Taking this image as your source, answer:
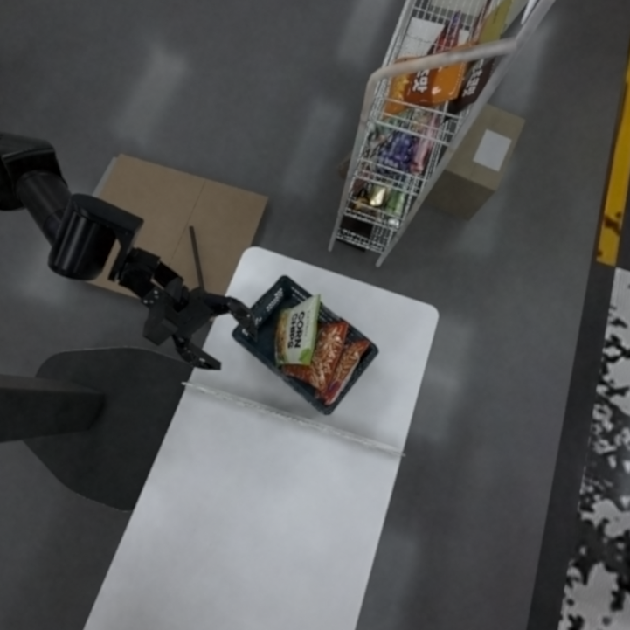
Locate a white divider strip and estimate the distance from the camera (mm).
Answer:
(314, 425), 990 mm

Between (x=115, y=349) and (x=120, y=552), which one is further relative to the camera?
(x=115, y=349)

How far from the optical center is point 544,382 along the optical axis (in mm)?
1826

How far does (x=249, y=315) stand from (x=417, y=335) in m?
0.565

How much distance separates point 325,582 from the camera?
3.095ft

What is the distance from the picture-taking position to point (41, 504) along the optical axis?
164.3 cm

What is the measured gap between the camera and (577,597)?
1625 mm

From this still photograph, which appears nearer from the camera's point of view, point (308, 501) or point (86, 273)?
point (86, 273)

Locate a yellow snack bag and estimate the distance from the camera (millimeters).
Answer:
(489, 31), 947 millimeters

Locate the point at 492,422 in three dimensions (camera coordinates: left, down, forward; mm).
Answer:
(-818, 494, 1776)

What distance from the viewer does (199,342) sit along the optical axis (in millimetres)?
1820

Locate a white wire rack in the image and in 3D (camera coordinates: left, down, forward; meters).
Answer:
(537, 14), at (-0.397, -0.536, 0.673)

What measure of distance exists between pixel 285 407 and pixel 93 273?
0.598m

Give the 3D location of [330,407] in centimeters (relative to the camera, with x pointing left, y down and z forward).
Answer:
(-3.6, 21.2, 88.2)

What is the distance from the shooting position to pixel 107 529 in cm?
163.0

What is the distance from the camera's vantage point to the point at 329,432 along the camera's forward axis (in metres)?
1.022

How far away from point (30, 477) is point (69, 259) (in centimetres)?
159.3

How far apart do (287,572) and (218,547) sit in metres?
0.182

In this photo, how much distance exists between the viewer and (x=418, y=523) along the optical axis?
1.671m

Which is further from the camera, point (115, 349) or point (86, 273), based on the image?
point (115, 349)
